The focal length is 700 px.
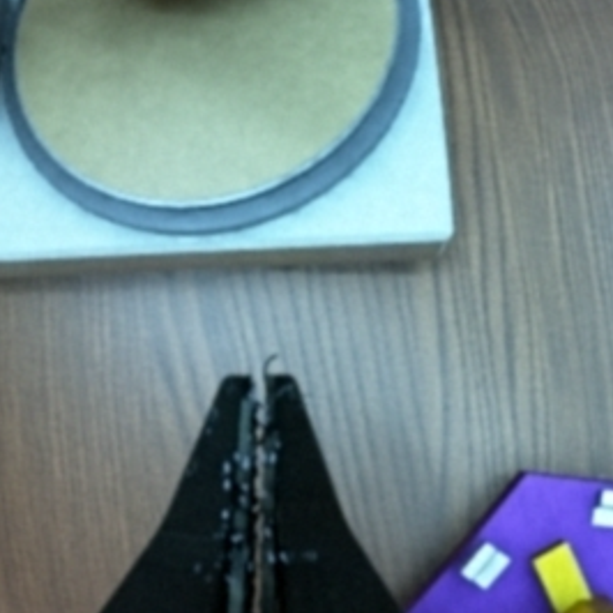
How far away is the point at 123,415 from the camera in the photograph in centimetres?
31.1

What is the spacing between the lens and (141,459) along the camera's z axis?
307 millimetres

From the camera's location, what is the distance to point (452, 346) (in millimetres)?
304

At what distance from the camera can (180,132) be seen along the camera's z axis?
264 mm

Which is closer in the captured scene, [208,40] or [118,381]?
[208,40]

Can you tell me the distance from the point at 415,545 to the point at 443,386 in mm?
72

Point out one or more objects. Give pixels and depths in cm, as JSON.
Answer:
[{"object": "machine", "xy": [81, 164], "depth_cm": 26.6}]

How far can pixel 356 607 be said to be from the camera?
0.220ft

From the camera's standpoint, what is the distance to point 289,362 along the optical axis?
30.8cm

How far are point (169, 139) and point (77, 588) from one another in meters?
0.212

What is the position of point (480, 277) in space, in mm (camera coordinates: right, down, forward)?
(78, -12, 307)

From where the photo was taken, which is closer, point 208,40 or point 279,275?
point 208,40

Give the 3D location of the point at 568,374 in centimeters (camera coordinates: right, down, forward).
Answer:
(11.8, 3.1, 29.8)

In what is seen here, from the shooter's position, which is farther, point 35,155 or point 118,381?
point 118,381

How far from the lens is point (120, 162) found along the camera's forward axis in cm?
26.5

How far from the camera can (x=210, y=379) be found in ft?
1.017

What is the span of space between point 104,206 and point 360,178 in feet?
0.339

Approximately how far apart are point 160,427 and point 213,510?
238 millimetres
